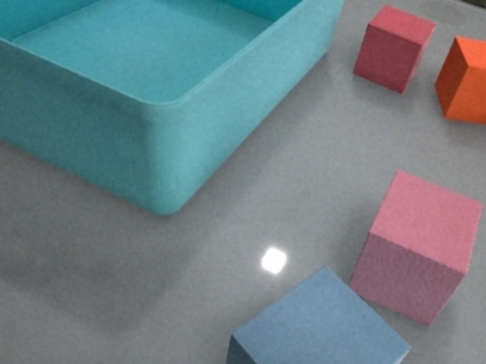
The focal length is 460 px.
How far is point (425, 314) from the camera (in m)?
0.289
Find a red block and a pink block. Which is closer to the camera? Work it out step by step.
Red block: at (398, 51), depth ≈ 46.0 cm
Pink block: at (404, 228), depth ≈ 27.0 cm
Depths: 27.0 < 46.0
Answer: pink block
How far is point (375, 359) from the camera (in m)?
0.210
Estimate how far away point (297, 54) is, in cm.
41.5
